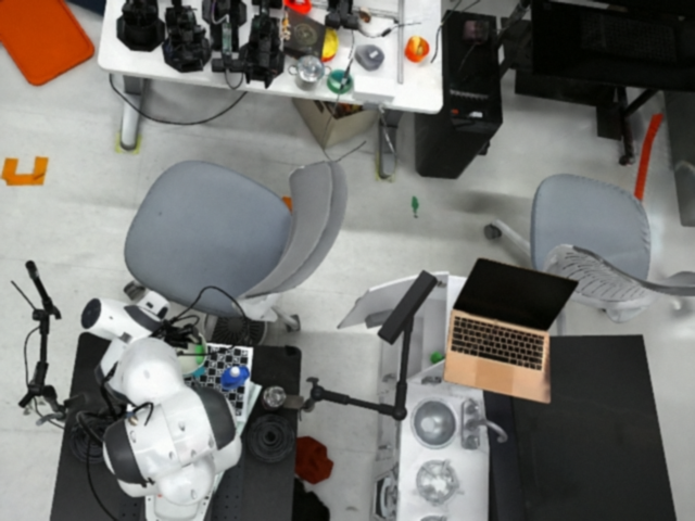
Who's closer to the camera, the point at (211, 134) or the laptop at (501, 317)?
laptop at (501, 317)
Who's farther from the camera here, the point at (590, 406) or the point at (148, 331)?
point at (590, 406)
So how far away from us is the point at (71, 370) in this picture in m?
2.62
What is the depth value of the gray office chair at (249, 244) in m?
2.34
How much further from the lens than the point at (43, 343) is the point at (198, 40) in m?
0.62
camera to the point at (252, 282) distance pls
(in m)
2.30
Roughly how far is the gray office chair at (249, 244) from the point at (211, 134) in the actual scene in m?
0.88
Please determine how far apart the point at (252, 282) and the point at (43, 343) are. (in m)
0.74
